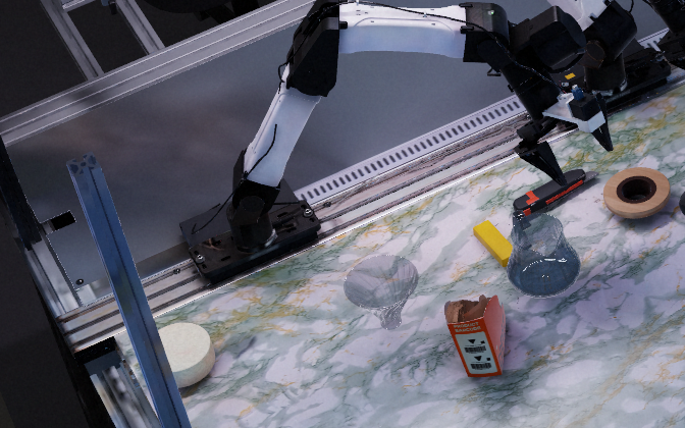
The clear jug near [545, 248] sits 3.73 m from the camera.
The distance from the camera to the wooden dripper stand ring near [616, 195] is 3.76 m.
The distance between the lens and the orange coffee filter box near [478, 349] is 3.54 m.
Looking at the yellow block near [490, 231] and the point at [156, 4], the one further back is the point at [156, 4].
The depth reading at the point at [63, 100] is 4.23 m.
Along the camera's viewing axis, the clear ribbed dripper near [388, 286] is 3.68 m out.
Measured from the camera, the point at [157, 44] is 4.29 m away.
